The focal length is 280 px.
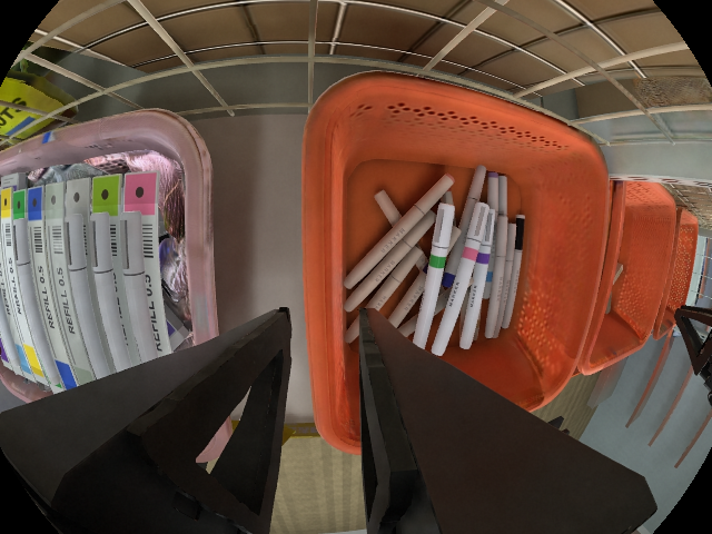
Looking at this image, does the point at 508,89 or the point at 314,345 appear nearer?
the point at 314,345

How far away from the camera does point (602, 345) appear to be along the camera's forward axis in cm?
25.5

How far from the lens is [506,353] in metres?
0.267

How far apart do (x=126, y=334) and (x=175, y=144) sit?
124mm

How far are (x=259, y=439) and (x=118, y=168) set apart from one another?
0.578 feet

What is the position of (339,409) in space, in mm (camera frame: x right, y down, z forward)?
(-12, 104, 182)

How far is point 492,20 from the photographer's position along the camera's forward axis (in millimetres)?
103

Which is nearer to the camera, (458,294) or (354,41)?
(354,41)

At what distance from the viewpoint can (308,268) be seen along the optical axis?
0.446 feet

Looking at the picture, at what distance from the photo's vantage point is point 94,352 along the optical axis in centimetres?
11.8

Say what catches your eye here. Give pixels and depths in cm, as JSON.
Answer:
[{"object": "white marker", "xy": [97, 350], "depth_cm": 12.1}]

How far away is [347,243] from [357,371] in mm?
118

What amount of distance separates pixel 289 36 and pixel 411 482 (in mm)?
240

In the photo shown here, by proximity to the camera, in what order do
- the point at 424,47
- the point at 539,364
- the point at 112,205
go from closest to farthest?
the point at 112,205
the point at 424,47
the point at 539,364

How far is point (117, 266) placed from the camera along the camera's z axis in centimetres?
12.3

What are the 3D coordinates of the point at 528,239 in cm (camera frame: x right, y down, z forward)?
(18.3, -2.9, 25.1)

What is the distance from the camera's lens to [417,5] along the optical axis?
4.11 inches

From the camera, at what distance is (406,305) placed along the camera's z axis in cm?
23.8
